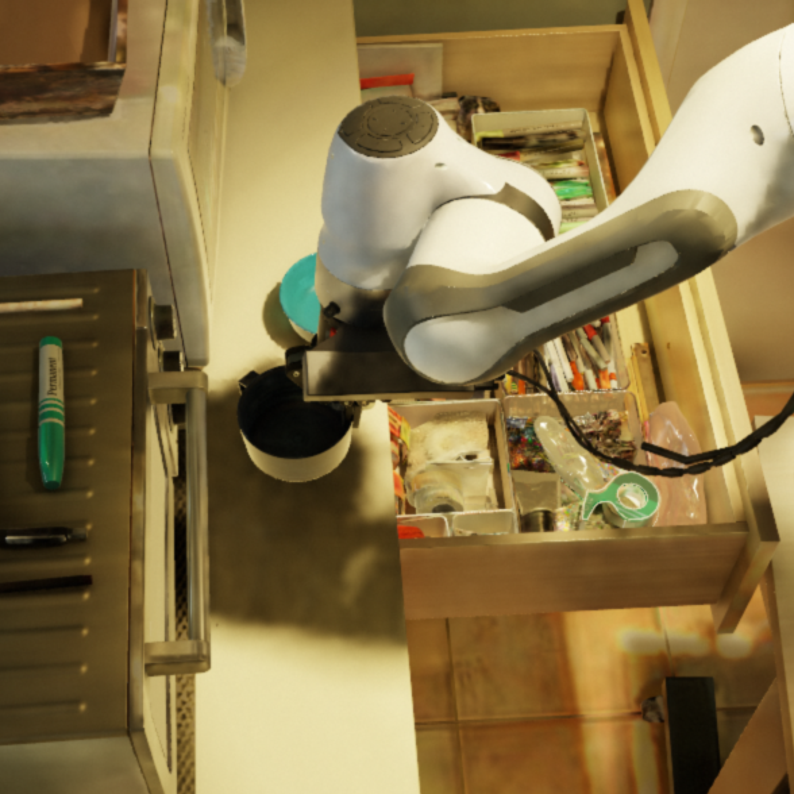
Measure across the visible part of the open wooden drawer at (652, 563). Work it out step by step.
Actual size ~ 36.4 cm
Edge pixels: (440, 618), (777, 531)
Size in pixels = sqrt((777 - 440)**2 + (618 - 531)**2) = 348 px
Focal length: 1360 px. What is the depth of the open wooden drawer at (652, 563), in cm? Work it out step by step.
Distance from the camera = focal length * actual size / size in pixels = 1360 * 36.4 / 348 = 142.3 cm
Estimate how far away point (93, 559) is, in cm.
97.2
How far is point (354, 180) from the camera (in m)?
0.966
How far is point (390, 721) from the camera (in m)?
1.174
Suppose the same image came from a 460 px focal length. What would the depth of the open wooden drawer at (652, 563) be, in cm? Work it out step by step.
Distance from the camera = focal length * actual size / size in pixels = 460 * 36.4 / 348 = 48.1 cm
